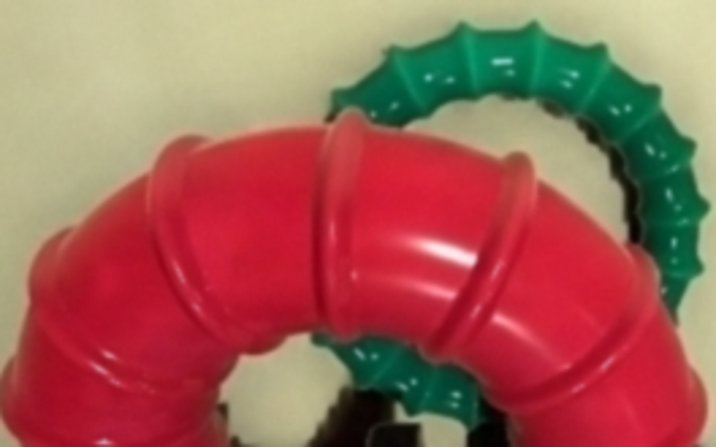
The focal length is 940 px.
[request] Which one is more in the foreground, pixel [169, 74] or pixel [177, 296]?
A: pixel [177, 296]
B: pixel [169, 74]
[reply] A
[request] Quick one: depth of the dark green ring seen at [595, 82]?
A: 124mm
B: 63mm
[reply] A
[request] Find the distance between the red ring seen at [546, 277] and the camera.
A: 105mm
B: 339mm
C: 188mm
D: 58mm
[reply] A
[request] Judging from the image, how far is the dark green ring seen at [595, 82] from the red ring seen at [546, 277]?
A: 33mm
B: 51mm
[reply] A
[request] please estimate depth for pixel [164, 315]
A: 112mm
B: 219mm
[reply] A
